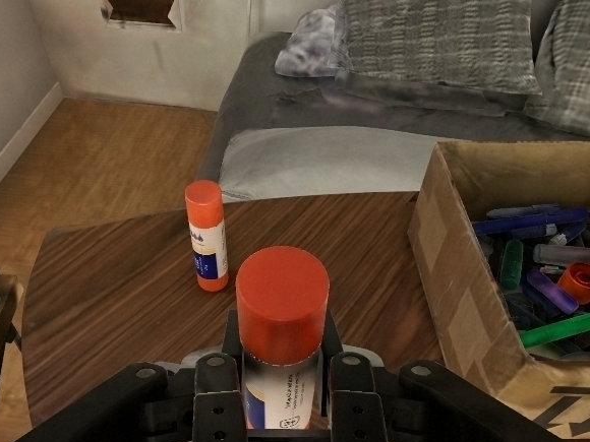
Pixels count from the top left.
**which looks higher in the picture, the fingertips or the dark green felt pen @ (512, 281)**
the dark green felt pen @ (512, 281)

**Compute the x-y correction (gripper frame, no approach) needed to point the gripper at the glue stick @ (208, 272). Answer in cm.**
left: 5.2, down: 5.3

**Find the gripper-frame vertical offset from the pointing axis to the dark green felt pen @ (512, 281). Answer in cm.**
down: 4.9

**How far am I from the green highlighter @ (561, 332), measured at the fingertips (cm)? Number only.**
26.3

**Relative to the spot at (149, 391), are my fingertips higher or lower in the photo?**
higher

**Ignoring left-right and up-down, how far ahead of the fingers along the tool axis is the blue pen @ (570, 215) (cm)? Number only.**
24.9

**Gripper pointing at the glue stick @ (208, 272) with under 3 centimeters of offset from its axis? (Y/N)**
N

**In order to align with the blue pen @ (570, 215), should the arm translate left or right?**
right

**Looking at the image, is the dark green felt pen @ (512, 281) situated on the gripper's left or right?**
right

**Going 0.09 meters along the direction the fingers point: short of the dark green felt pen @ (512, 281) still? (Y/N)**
Y

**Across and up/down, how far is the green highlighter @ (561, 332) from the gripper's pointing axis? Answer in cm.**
right: 20.3, down: 7.3

